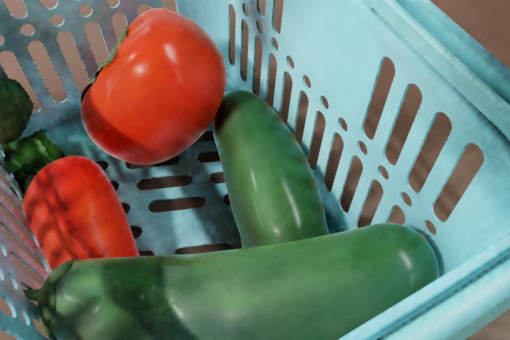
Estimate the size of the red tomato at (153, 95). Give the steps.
Actual size: about 8.7 cm
Endpoints: (113, 156), (201, 26)
Size in the image = sqrt((201 - 113)^2 + (156 - 26)^2) = 157 px
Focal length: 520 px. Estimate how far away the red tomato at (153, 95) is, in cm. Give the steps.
Depth = focal length * actual size / size in the image = 520 * 8.7 / 157 = 28.8 cm
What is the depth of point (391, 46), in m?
0.202
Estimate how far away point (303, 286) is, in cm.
20.0
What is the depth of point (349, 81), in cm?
23.8
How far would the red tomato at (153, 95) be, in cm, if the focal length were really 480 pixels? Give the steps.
Depth = focal length * actual size / size in the image = 480 * 8.7 / 157 = 26.6 cm
